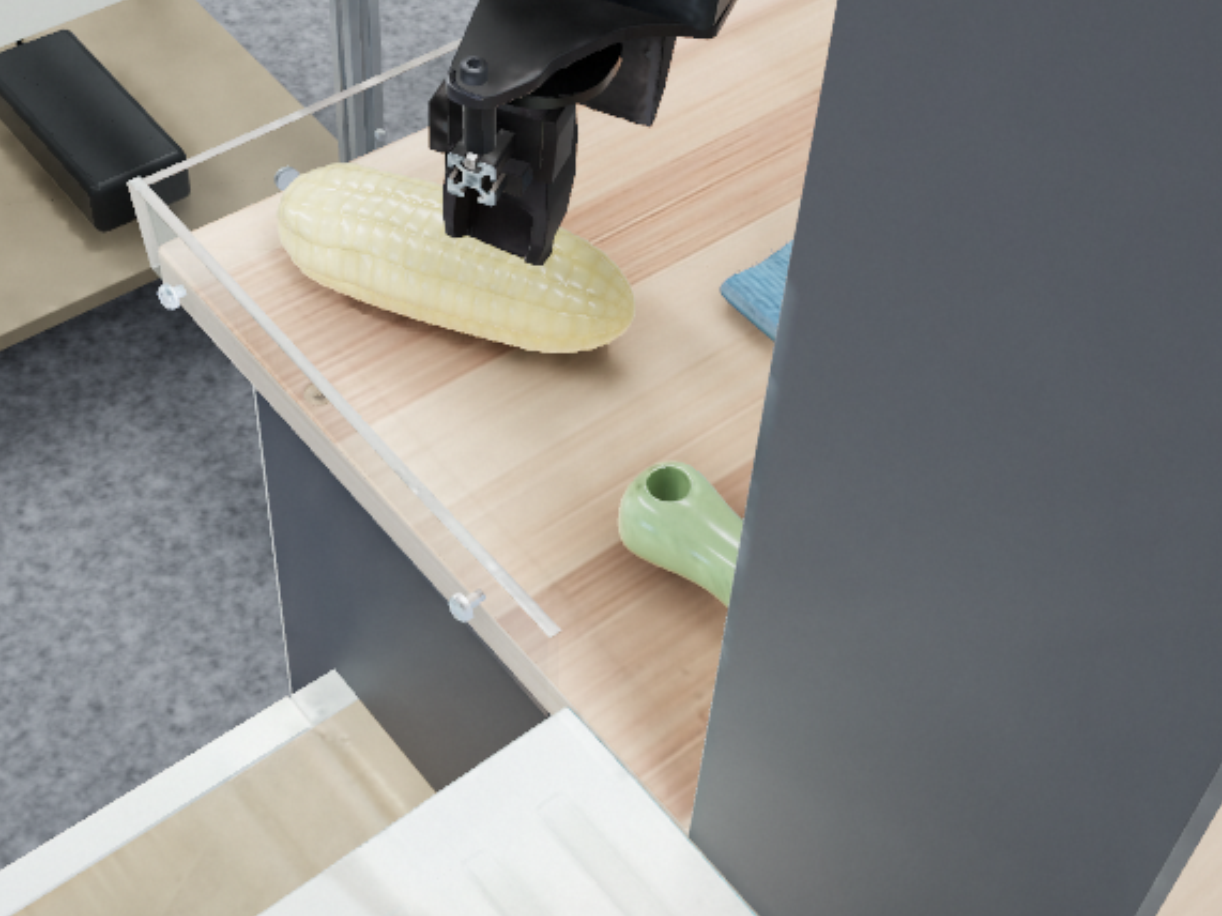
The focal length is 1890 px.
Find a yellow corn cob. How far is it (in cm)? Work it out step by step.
Position in the image: (411, 268)
Endpoints: (278, 205), (635, 316)
Size in the image = sqrt((635 - 278)^2 + (316 - 205)^2) = 374 px
True size ≈ 8.8 cm
Distance = focal length * true size / size in the image = 1890 * 8.8 / 374 = 44.5 cm
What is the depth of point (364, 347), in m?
0.46
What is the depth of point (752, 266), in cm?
48.1
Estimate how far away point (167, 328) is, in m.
1.15
